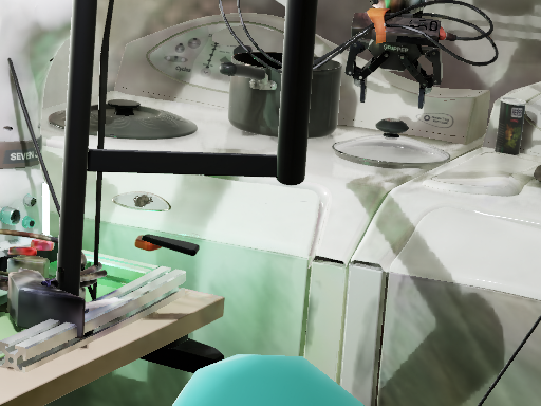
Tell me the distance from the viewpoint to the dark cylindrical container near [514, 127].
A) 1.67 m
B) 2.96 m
B

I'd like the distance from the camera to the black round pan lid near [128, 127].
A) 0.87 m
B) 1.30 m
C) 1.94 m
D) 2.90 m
D

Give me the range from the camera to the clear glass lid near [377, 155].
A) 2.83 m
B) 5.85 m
A

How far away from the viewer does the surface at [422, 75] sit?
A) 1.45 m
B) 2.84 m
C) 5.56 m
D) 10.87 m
B

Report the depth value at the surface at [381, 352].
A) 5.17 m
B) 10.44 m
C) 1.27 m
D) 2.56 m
D

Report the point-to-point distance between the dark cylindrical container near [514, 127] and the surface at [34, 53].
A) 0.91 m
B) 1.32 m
A

